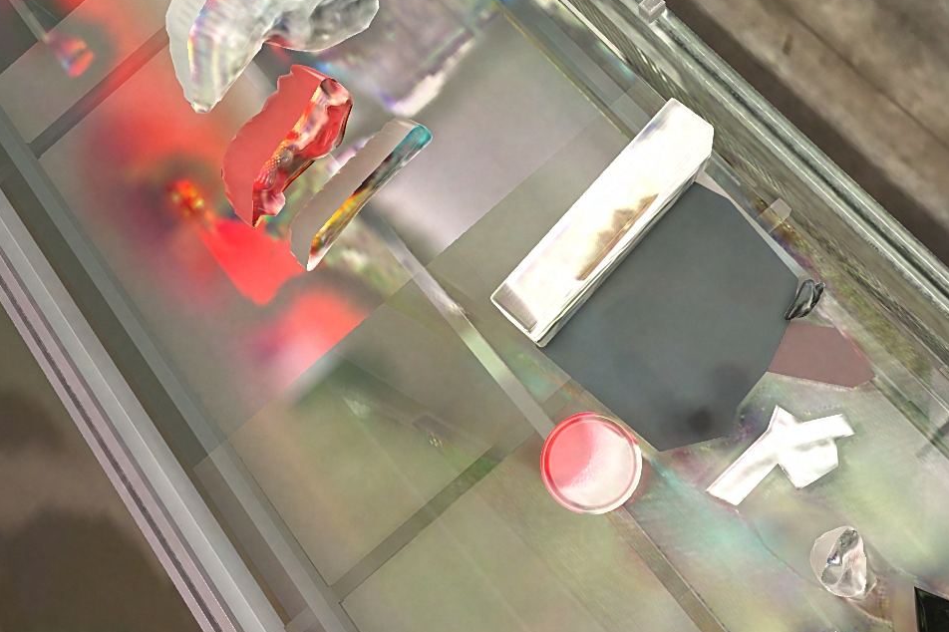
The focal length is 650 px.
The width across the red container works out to 6.1 inches.
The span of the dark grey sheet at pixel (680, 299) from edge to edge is 16.7 inches.
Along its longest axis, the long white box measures 19.0 inches.
